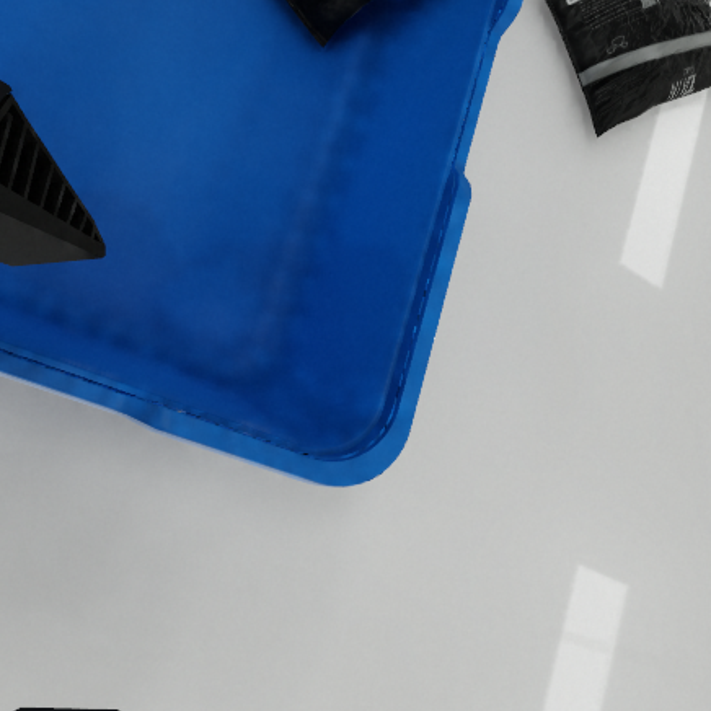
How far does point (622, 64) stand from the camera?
1.255ft

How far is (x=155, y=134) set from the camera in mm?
289

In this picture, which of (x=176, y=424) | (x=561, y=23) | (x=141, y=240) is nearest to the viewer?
(x=176, y=424)

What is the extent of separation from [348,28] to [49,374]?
22.8cm

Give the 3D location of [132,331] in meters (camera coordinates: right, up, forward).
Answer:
(-0.086, 0.009, 0.272)

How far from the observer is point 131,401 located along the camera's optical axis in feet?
0.664

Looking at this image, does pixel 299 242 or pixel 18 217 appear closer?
pixel 18 217

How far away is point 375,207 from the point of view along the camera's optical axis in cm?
28.4

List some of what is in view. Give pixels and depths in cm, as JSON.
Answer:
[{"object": "black packet", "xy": [638, 10], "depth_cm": 38.7}]

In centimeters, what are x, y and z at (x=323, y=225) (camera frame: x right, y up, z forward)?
(-1.4, 5.6, 30.6)

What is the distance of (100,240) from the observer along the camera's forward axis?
0.517 ft

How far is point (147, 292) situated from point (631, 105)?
0.922ft

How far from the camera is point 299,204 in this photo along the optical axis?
310mm

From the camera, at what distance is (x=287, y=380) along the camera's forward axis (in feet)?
0.908

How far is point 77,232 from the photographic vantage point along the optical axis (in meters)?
0.149

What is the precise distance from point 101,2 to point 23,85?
0.165 ft

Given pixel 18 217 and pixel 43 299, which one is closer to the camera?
pixel 18 217
